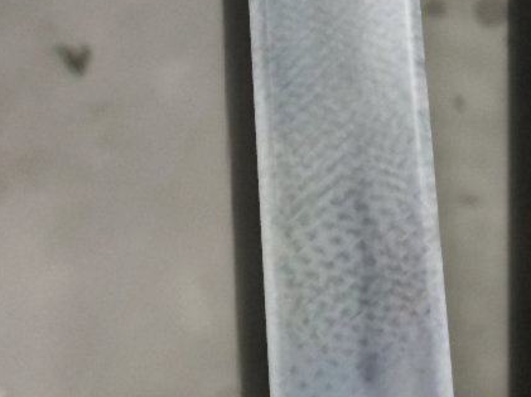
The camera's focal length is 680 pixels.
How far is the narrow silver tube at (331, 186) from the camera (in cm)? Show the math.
True size ~ 2.3 cm
Edge pixels: (258, 191), (436, 181)
Size in the image = sqrt((436 - 258)**2 + (191 - 181)**2) = 178 px
Depth = focal length * true size / size in the image = 680 * 2.3 / 178 = 8.8 cm
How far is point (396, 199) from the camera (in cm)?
8.9
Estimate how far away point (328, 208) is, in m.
0.09
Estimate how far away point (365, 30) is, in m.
0.09
